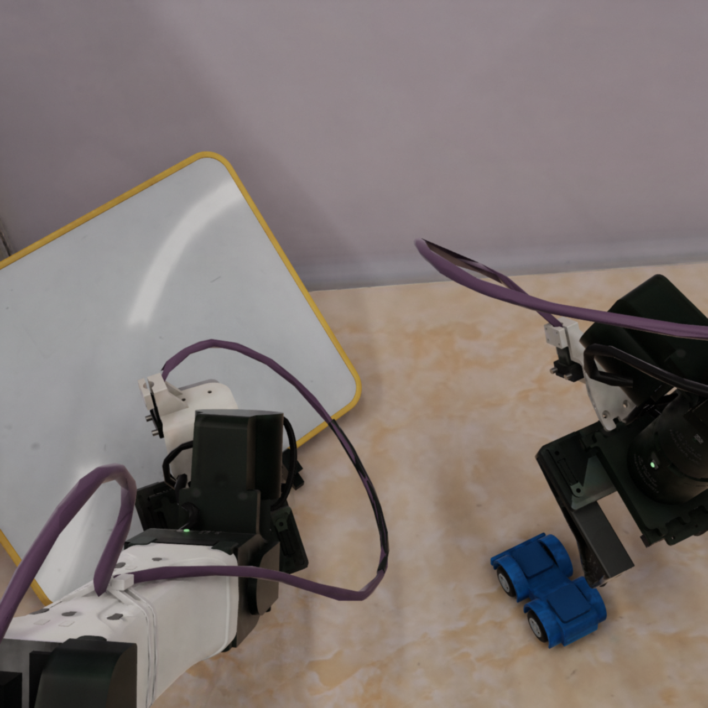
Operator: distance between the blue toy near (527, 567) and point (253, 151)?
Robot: 51.0 cm.
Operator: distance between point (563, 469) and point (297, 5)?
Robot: 50.7 cm.
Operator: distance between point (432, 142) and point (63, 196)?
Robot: 40.1 cm.
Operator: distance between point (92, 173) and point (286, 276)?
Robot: 26.9 cm.
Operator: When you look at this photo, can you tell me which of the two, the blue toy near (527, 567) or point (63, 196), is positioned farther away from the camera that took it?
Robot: Point (63, 196).
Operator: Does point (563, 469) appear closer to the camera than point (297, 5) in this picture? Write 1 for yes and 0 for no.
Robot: 1
